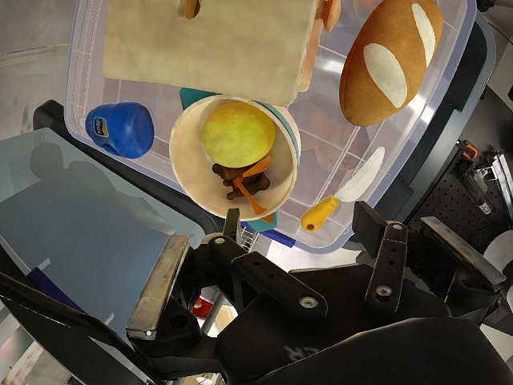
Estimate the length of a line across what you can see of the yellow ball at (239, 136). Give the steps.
True size ≈ 6.0 cm
Endpoints: (214, 111), (261, 158)
Apparent size = √((261 − 214)² + (158 − 111)²) = 66 px
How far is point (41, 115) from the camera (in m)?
0.425
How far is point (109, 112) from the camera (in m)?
0.255
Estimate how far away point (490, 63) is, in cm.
20.1
